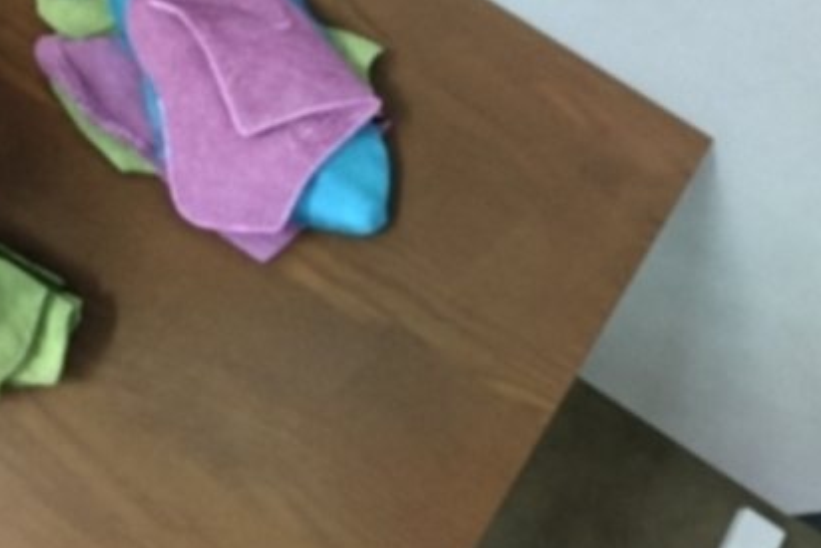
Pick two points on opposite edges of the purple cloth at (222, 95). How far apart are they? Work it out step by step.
True size ≈ 17.4 cm
Opposite edges: (165, 149), (306, 17)
Size in pixels = sqrt((306 - 165)^2 + (149 - 17)^2) = 193 px
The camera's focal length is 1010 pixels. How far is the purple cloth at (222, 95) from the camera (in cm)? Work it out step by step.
Depth = focal length * true size / size in pixels = 1010 * 17.4 / 193 = 91.1 cm
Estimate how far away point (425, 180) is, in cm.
93.0
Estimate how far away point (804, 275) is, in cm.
106.5
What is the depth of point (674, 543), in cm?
158.2
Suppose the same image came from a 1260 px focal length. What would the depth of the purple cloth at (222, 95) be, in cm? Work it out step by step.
Depth = focal length * true size / size in pixels = 1260 * 17.4 / 193 = 113.6 cm
